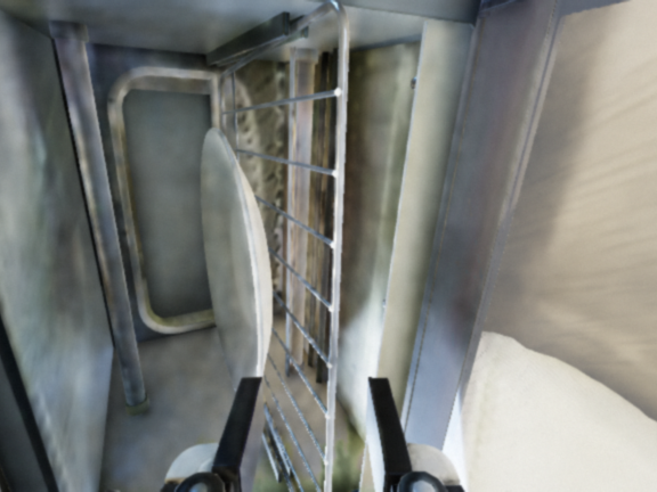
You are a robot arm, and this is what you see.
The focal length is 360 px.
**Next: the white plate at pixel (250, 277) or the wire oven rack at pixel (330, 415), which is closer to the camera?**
Pretty sure it's the wire oven rack.

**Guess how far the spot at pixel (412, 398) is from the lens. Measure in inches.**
About 7.4 inches from the camera.

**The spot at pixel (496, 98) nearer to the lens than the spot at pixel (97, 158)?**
yes

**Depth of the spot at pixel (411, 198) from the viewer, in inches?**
5.9 inches from the camera.

